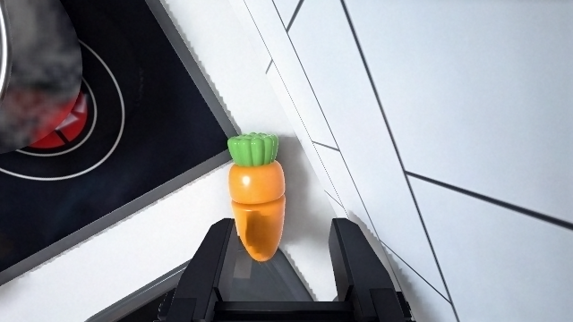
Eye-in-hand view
(1) quick check: the carrot at column 264, row 231 left or right of the tool tip
Solution: Left, that's it.
(2) Is the gripper's aim off point column 160, row 218 by no more than 4.8cm? True or false?
Solution: False
(3) Give the along-axis distance from the fingertip plane to the carrot at column 264, row 231. Answer in centimetres.
Solution: It's 1.1cm.
(4) Is the tool tip closer to point column 53, row 2 or point column 5, row 15?
Solution: Point column 5, row 15 is closer.
(5) If we only count the gripper's forward direction, how far is point column 160, row 218 from the fingertips, in centimetres?
Solution: Roughly 2.9cm.
